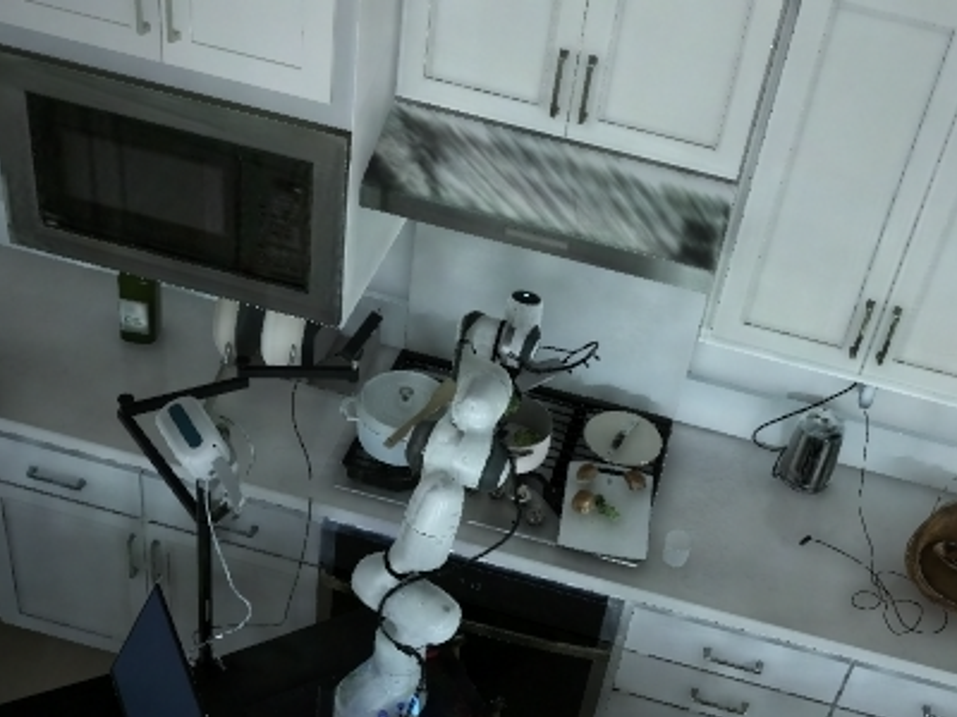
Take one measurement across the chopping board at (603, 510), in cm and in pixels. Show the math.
Real span ≈ 21.7 cm
Edges: (562, 504), (650, 517)
Apparent span = √((650 − 562)² + (517 − 504)²) = 89 px
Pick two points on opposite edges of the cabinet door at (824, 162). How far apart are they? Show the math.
Real span ≈ 35.2 cm
Edges: (761, 145), (927, 191)
Apparent span = √((927 − 761)² + (191 − 145)²) = 172 px
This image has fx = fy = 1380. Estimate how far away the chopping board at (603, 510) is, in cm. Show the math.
Depth = focal length × real span / apparent span = 1380 × 21.7 / 89 = 336.5 cm
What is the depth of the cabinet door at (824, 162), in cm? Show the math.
Depth = focal length × real span / apparent span = 1380 × 35.2 / 172 = 282.4 cm
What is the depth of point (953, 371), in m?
3.089
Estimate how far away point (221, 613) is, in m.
3.655
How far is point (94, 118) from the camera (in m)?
2.784
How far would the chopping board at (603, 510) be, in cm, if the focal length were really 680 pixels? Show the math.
Depth = focal length × real span / apparent span = 680 × 21.7 / 89 = 165.8 cm
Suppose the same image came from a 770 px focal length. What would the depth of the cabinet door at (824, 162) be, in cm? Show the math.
Depth = focal length × real span / apparent span = 770 × 35.2 / 172 = 157.6 cm
